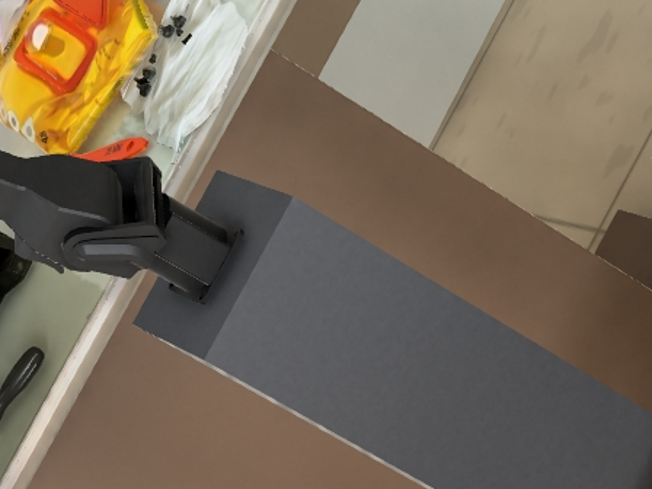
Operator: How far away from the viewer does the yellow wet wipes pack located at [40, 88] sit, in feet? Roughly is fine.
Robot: 8 feet.
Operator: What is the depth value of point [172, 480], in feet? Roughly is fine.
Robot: 9 feet.
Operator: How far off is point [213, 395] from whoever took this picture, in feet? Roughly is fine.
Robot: 9 feet.
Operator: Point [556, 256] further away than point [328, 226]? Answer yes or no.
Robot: Yes.
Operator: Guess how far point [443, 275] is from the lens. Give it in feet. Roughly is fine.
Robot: 9 feet.
